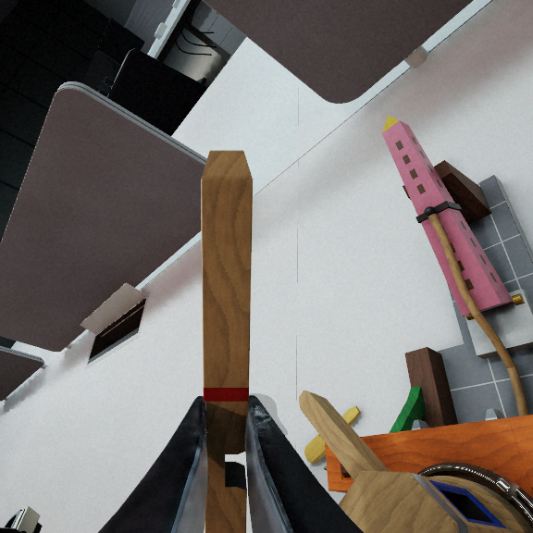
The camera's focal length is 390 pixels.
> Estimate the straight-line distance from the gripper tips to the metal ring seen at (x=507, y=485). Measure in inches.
4.2
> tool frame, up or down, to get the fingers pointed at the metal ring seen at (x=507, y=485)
down
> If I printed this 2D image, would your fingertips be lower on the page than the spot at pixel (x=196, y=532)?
no
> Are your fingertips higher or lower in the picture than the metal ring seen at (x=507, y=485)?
higher
